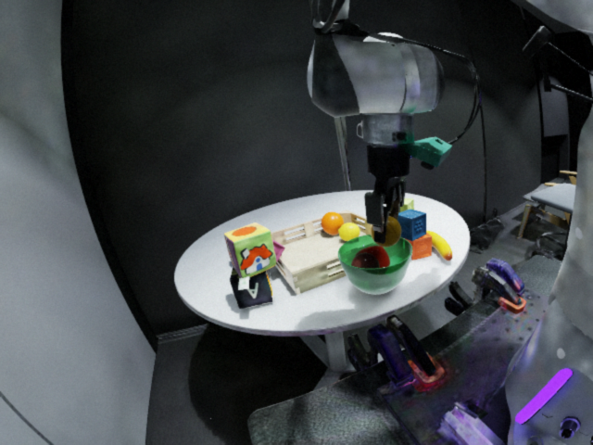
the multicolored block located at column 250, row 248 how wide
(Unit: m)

0.090

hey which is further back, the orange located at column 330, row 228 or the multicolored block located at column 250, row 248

orange

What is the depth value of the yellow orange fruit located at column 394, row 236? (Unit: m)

0.455

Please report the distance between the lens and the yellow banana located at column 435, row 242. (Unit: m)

0.591

